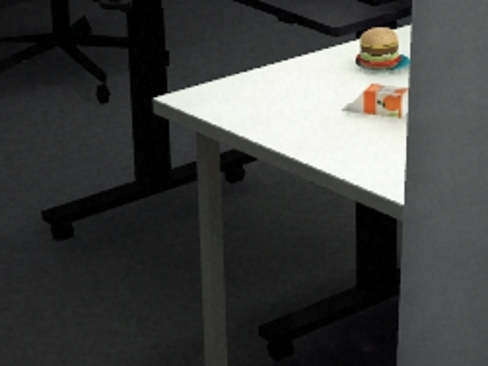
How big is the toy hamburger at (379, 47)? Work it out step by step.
Actual size ~ 7.5 cm
Endpoints: (379, 27), (379, 69)
Size in pixels = 69 - 27 = 42 px
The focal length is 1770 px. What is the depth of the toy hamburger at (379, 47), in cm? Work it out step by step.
Depth = focal length * actual size / size in pixels = 1770 * 7.5 / 42 = 316.1 cm
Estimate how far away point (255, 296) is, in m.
4.069
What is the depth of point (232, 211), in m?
4.533
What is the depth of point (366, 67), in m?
3.175
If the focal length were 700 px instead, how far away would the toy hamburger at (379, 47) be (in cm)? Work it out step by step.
Depth = focal length * actual size / size in pixels = 700 * 7.5 / 42 = 125.0 cm
